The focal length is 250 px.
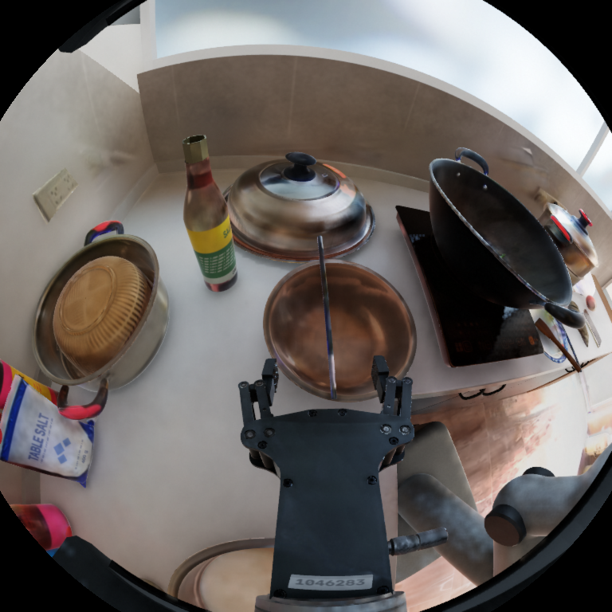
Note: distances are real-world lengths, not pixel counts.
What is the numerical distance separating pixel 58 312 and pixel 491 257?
1.997 ft

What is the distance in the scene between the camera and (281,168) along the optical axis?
46.1cm

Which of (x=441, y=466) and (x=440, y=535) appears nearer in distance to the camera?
(x=440, y=535)

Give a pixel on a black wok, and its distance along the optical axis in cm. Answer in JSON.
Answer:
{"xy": [519, 276], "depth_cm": 21.9}

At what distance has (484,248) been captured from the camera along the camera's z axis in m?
0.242

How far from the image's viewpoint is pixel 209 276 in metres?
0.348

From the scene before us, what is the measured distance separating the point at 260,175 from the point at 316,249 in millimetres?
196

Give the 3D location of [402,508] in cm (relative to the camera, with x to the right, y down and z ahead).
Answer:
(31.3, 65.2, 56.4)

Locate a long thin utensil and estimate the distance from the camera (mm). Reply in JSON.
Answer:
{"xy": [331, 381], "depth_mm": 258}

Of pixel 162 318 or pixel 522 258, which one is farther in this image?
pixel 522 258

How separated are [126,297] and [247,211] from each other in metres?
0.252

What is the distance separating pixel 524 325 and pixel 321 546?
0.523 meters

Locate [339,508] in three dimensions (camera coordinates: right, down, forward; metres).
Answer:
(0.014, 0.082, 0.076)

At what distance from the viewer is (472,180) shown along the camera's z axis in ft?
1.340

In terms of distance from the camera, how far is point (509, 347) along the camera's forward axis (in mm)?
324

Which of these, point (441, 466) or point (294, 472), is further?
point (441, 466)

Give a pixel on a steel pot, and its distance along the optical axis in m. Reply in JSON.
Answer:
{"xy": [137, 352], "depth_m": 0.265}

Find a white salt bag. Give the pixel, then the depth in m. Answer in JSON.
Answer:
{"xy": [75, 449], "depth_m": 0.183}

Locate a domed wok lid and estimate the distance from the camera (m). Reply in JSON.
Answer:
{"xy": [276, 213], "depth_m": 0.407}

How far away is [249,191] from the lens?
1.383ft

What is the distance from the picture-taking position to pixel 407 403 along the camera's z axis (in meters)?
0.129

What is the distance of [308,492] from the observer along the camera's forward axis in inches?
3.31
